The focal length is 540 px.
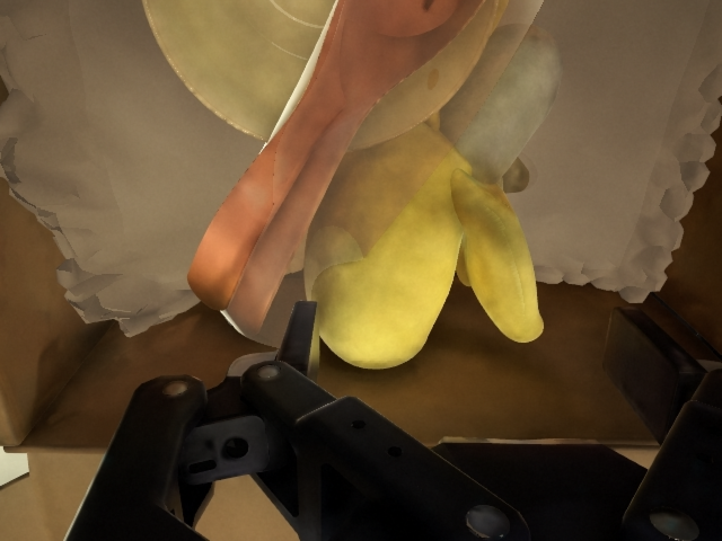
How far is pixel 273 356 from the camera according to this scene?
0.13 metres

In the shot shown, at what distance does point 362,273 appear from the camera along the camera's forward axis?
157 mm

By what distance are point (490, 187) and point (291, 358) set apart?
7.6cm

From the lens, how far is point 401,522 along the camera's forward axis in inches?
3.09

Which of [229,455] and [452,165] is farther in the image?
[452,165]

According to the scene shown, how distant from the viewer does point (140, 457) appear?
9.0 cm

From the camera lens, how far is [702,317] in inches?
7.72

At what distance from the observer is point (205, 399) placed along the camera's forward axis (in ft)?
0.36

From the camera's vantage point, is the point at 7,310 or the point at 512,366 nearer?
the point at 7,310

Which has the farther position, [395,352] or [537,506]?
[395,352]

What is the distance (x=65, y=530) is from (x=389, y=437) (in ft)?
0.42

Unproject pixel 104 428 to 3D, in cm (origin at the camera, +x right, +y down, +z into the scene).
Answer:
(-7.6, 4.7, 15.8)

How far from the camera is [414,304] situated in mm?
161

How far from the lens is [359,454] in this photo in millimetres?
85

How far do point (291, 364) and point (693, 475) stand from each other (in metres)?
0.08

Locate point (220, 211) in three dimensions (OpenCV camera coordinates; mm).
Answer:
(-43, -18, 166)

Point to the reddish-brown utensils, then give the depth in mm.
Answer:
(398,117), 126 mm

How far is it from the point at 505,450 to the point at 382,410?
71 mm
